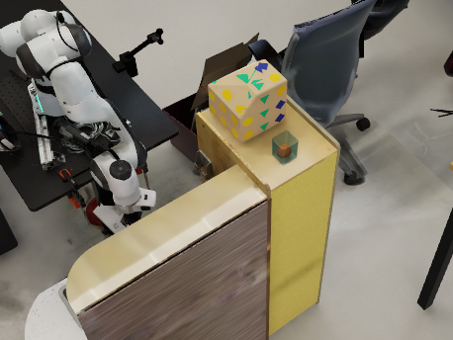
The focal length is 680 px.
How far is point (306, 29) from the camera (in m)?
2.425
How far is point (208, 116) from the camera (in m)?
2.163
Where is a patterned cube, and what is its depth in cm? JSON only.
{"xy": [240, 111], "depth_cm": 200.0}
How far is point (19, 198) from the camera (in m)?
3.181
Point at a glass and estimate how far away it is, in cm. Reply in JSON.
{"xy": [285, 135], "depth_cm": 204.5}
